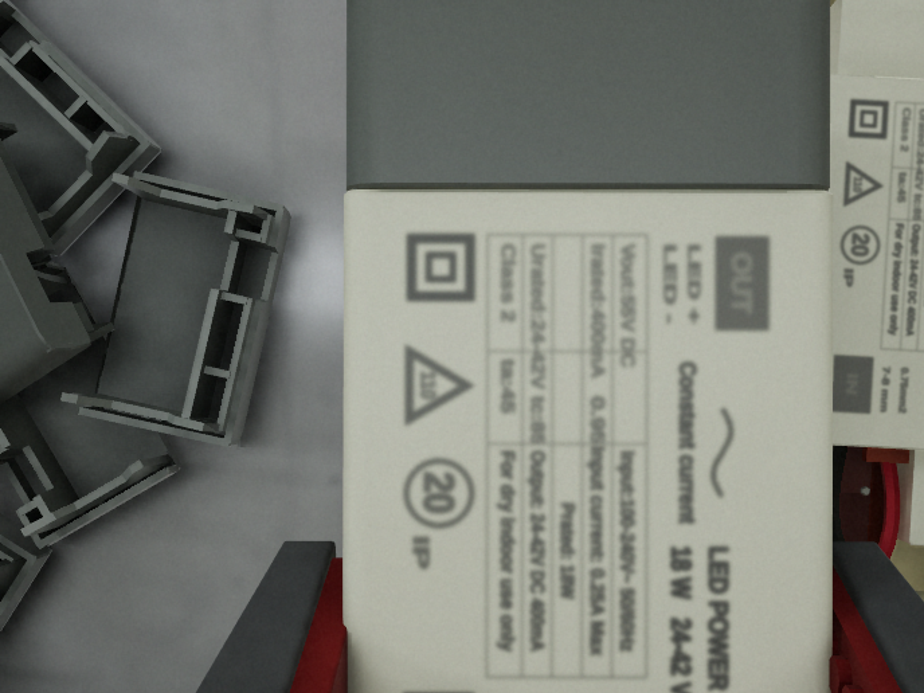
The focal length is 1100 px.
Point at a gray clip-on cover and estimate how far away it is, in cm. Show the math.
Pixel: (200, 261)
Opposite edges: (148, 429), (204, 186)
Apparent span = √((204 - 148)² + (429 - 186)²) = 249 px
Real span ≈ 4.0 cm
Depth = focal length · real span / apparent span = 1100 · 4.0 / 249 = 17.7 cm
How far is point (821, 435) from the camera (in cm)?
8.8
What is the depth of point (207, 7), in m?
0.19
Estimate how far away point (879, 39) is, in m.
0.16
